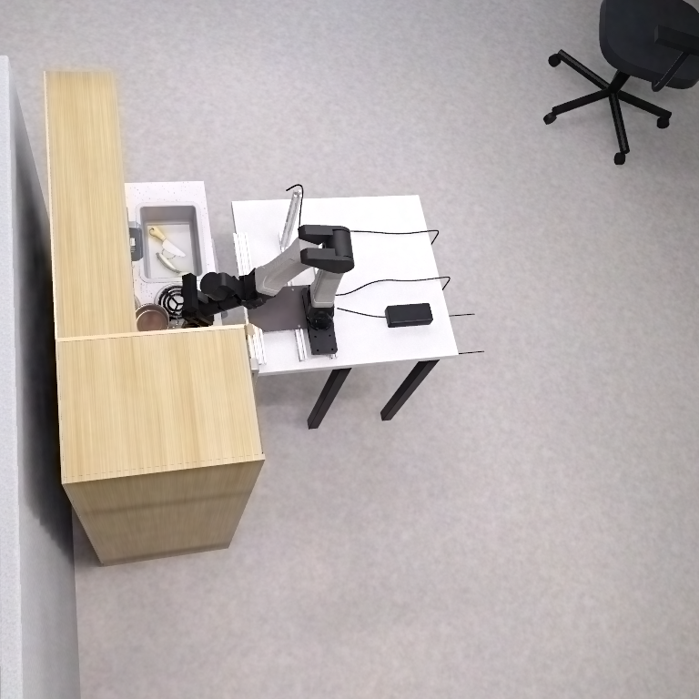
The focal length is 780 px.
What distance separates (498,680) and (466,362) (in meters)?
1.112

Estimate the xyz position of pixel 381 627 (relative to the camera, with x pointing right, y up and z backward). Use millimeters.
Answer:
(104, -894, -2496)

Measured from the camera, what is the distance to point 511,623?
259.1 centimetres

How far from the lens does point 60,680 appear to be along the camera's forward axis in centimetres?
181.6

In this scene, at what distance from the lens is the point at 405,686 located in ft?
8.003

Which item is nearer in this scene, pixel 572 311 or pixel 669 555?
pixel 669 555

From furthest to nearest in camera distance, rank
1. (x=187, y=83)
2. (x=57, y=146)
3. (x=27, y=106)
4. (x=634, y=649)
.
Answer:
(x=187, y=83) > (x=27, y=106) > (x=634, y=649) > (x=57, y=146)

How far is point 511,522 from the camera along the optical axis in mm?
2732

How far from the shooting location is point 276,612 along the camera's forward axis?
8.025 feet

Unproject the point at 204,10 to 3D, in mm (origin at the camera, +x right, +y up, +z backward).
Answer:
(-632, 1476, -3378)

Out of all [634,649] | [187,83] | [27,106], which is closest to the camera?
[634,649]

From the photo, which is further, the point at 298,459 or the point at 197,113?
the point at 197,113

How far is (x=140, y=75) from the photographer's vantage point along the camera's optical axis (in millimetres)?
3168

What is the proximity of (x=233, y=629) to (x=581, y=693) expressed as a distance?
3.801 ft

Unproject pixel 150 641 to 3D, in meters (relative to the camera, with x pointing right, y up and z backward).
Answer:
(-0.599, -0.879, -2.338)

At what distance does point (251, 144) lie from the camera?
3.147 m

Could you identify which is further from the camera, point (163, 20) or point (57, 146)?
point (163, 20)

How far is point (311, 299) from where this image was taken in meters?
1.957

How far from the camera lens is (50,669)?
167.3cm

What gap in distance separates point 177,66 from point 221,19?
13.44 inches

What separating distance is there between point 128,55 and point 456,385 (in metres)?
1.898

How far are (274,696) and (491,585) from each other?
80.0 cm

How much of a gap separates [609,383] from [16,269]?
2236 mm
